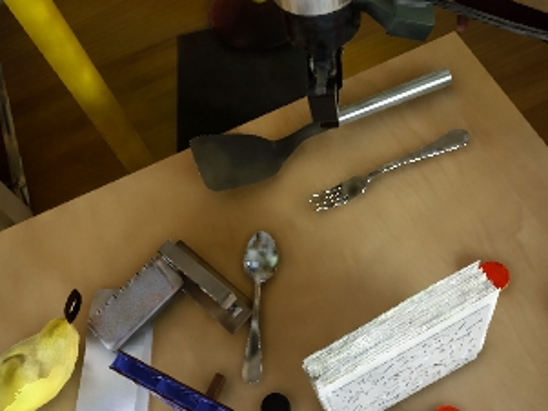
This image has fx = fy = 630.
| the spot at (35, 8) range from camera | 94.2 cm |
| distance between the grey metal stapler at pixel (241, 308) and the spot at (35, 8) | 57.7 cm |
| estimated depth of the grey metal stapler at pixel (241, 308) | 73.1 cm |
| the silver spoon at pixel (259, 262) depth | 75.7 cm |
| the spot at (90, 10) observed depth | 214.8 cm |
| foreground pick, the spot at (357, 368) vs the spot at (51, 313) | The spot at (357, 368) |
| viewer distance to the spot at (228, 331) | 72.2 cm |
